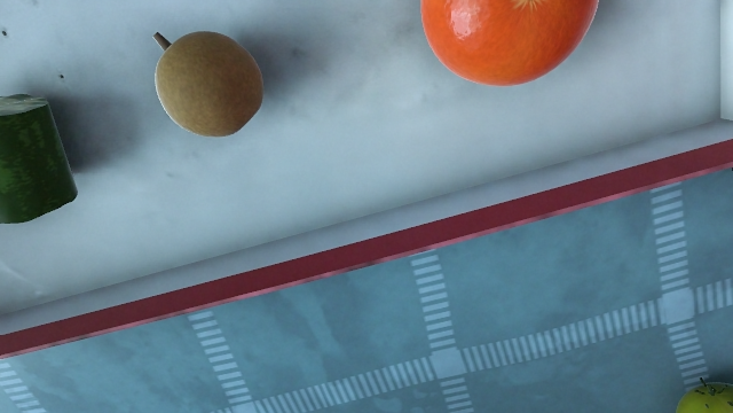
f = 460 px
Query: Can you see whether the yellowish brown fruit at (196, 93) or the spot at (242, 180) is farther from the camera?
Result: It would be the spot at (242, 180).
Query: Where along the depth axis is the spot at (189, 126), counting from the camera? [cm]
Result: The depth is 12.3cm.
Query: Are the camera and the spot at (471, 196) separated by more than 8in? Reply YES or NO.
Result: NO
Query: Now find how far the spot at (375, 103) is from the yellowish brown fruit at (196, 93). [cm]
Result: I get 5.5cm.
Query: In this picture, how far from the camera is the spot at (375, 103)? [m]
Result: 0.147m, roughly.
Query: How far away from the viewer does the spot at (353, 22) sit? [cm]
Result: Estimated at 13.8cm.
